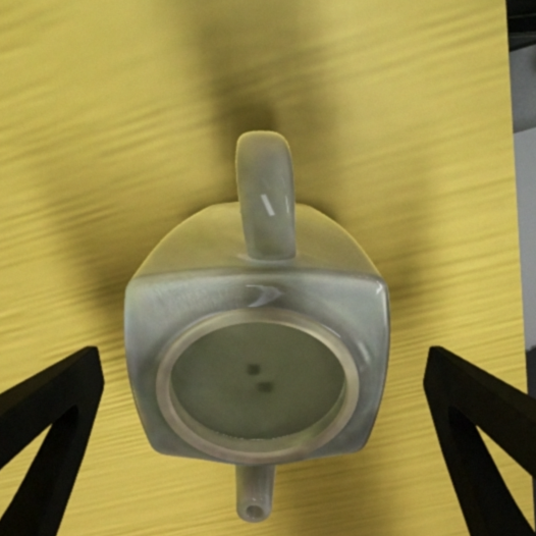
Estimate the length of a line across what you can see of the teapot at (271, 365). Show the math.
True span: about 7.5 cm
Endpoints: (172, 230), (337, 455)
Span in pixels = sqrt((337 - 172)^2 + (455 - 230)^2) = 279 px
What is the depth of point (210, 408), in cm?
12.3
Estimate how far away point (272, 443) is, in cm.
10.6
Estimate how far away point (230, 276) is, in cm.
8.7
